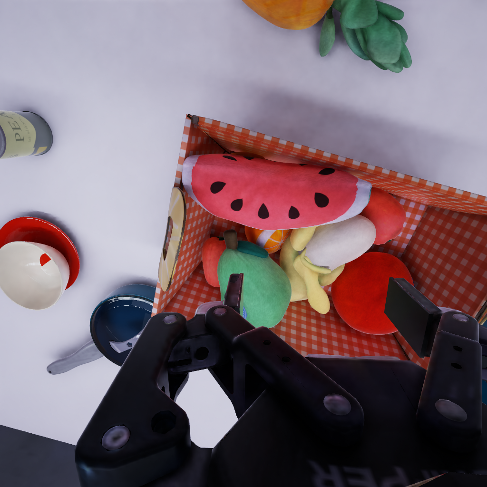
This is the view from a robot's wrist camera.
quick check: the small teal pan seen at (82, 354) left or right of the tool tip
Left, as far as I can tell.
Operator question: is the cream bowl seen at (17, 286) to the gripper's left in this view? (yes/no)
Yes
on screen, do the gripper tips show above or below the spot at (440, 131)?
The gripper tips appear below the spot at (440, 131) in the camera image.
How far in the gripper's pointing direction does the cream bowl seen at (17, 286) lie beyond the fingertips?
Around 14.7 cm to go.
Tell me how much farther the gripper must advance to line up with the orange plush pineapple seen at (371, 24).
Around 9.6 cm to go.
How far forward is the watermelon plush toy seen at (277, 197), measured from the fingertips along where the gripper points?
Approx. 5.6 cm.
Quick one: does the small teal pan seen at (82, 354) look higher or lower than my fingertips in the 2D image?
In the 2D image, the small teal pan seen at (82, 354) appears lower than the fingertips.
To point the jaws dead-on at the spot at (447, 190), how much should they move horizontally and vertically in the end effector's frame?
You'd move 10.0 cm right and 4.6 cm up.
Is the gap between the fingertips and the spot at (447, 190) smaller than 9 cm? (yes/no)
No
